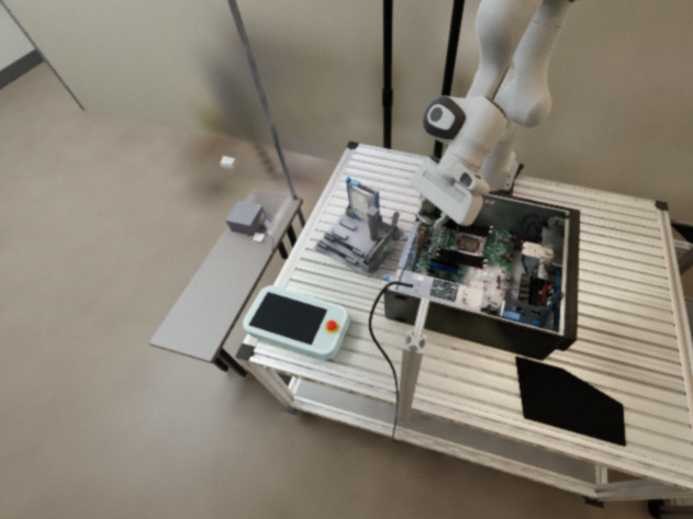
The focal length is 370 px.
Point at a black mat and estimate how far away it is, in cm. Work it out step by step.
Location: (585, 410)
Opposite edges: (562, 428), (577, 376)
Span in pixels = sqrt((577 - 562)^2 + (428 - 376)^2) = 54 px
True span: about 14.3 cm
Depth = focal length * true span / span in pixels = 370 * 14.3 / 54 = 98.0 cm
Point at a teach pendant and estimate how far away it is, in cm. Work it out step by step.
Location: (288, 320)
Opposite edges: (251, 307), (343, 336)
Span in pixels = sqrt((343 - 251)^2 + (336 - 307)^2) = 96 px
True span: about 27.0 cm
Depth = focal length * true span / span in pixels = 370 * 27.0 / 96 = 104.1 cm
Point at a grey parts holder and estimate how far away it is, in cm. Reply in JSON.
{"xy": [356, 235], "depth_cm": 121.6}
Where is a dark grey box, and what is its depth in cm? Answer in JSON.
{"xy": [249, 219], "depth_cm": 153.8}
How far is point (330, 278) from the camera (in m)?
1.136
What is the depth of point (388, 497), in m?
1.374
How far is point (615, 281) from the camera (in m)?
1.138
